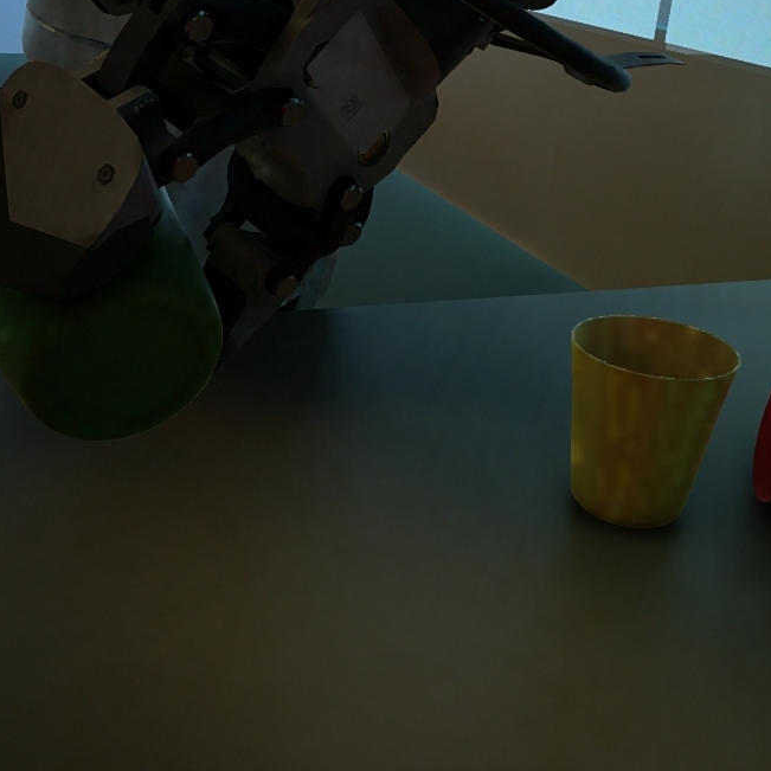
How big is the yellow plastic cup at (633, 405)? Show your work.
Physical size ≈ 10.5 cm
Endpoints: (591, 513), (667, 320)
Apparent size = √((667 − 591)² + (513 − 320)²) = 207 px
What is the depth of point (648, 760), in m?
0.393
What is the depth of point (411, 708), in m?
0.409
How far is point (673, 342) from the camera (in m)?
0.560
